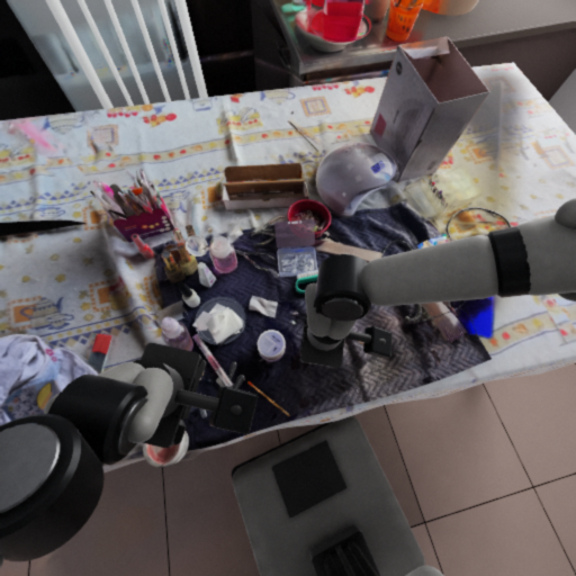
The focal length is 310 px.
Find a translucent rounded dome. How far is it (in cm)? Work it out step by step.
Location: (361, 173)
Edges: (320, 197), (385, 151)
Apparent span = √((385 − 320)² + (197 − 151)²) = 80 px
Actual span ≈ 17.8 cm
Distance = focal length × actual span ÷ apparent span = 310 × 17.8 ÷ 80 = 69.0 cm
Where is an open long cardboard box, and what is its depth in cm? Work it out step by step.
Location: (234, 200)
Edges: (222, 189), (307, 184)
Apparent span = √((307 − 222)² + (189 − 184)²) = 85 px
Actual span ≈ 20.5 cm
Distance = focal length × actual span ÷ apparent span = 310 × 20.5 ÷ 85 = 74.8 cm
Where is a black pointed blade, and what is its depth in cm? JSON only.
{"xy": [27, 225], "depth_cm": 70.7}
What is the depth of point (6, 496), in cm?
15.6
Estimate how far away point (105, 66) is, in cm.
140.3
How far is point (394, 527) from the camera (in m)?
0.95
